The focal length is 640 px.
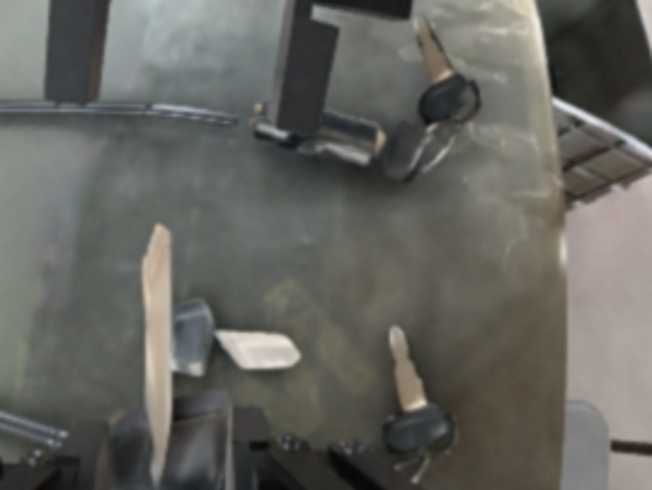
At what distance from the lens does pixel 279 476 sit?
93mm

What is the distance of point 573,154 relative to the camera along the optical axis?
101.4cm

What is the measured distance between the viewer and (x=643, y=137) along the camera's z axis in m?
1.080

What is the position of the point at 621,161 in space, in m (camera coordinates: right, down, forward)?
(0.505, -0.146, 1.019)

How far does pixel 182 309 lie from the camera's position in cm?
22.8

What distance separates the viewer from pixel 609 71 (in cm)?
117.7

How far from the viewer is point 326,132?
0.247 meters

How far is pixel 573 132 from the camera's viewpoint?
944 mm

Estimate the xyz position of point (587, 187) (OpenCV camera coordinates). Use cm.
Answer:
(48.7, -11.0, 113.1)

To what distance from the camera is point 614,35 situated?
3.850 feet

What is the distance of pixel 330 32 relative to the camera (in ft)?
0.338

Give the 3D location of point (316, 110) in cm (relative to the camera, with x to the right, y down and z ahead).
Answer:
(-0.1, -2.2, 10.6)
